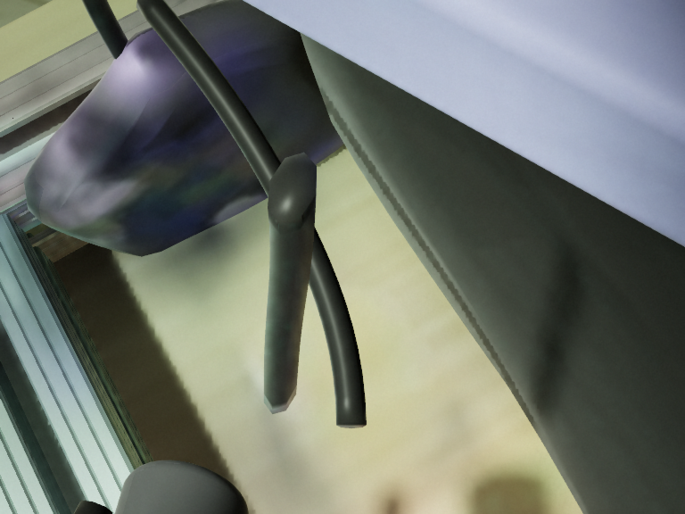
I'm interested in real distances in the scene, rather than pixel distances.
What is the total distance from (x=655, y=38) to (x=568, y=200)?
62 millimetres

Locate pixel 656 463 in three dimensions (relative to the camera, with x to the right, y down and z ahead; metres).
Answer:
(0.056, 0.037, 0.194)

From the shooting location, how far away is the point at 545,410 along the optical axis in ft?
0.820

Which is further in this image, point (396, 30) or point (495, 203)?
point (495, 203)

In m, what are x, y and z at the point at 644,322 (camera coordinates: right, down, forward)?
(0.045, 0.010, 0.161)

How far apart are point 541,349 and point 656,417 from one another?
1.75 inches

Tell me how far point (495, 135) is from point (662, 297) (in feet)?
0.141

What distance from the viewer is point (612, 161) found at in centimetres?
11.1

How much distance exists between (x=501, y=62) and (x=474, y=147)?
0.258 feet

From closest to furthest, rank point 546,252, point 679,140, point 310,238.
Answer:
point 679,140
point 310,238
point 546,252

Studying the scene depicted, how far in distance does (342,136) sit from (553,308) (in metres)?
0.108

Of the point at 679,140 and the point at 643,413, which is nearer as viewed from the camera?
the point at 679,140

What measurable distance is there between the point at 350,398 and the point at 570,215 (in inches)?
2.39

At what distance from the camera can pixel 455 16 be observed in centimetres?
10.7

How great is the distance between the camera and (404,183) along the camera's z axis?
24.0 centimetres

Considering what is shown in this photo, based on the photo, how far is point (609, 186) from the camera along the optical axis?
0.381ft

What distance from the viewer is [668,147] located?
0.103 meters

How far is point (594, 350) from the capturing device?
0.624 feet

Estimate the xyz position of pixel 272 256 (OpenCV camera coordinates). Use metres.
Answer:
(-0.008, 0.000, 0.124)

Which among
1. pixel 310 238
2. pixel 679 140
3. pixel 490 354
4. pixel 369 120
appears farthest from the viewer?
pixel 490 354

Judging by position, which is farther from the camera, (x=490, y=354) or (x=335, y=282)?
(x=490, y=354)

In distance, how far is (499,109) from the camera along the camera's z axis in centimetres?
11.7

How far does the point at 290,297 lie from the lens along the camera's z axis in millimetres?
131
